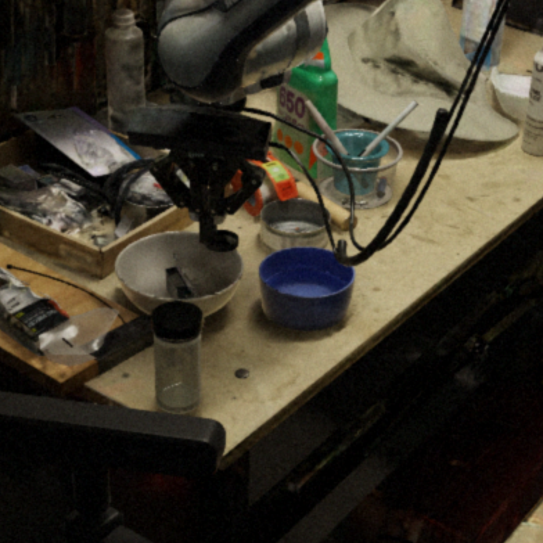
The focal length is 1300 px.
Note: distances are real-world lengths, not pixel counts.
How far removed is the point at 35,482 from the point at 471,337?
587 millimetres

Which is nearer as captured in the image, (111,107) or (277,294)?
(277,294)

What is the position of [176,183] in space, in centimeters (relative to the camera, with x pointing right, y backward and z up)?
(-10.5, -144.4, 9.7)

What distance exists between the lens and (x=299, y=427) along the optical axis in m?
1.365

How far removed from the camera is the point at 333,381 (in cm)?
139.4

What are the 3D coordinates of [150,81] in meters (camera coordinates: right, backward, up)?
(-0.181, -1.955, 0.285)

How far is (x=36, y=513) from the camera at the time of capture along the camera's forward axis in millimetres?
2136

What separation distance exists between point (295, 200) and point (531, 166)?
0.370m

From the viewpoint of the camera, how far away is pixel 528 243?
1.741 m

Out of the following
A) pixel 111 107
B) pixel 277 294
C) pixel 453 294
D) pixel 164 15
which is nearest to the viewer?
pixel 164 15

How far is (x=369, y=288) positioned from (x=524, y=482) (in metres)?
0.600

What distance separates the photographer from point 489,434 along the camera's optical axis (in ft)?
6.624

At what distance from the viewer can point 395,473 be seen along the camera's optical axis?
76.23 inches

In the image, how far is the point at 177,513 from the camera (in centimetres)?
129.6

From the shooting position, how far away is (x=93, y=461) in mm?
844

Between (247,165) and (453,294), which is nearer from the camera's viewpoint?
(247,165)

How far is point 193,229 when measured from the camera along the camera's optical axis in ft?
5.286

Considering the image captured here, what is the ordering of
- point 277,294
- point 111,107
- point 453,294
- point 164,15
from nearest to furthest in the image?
point 164,15, point 277,294, point 453,294, point 111,107

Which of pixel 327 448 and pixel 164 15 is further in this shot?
pixel 327 448

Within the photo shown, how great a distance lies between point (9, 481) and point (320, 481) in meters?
0.758

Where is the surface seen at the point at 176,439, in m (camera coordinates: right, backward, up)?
(-0.061, -0.831, -0.107)

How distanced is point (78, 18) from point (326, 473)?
69.9 centimetres

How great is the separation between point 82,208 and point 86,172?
7.7 cm
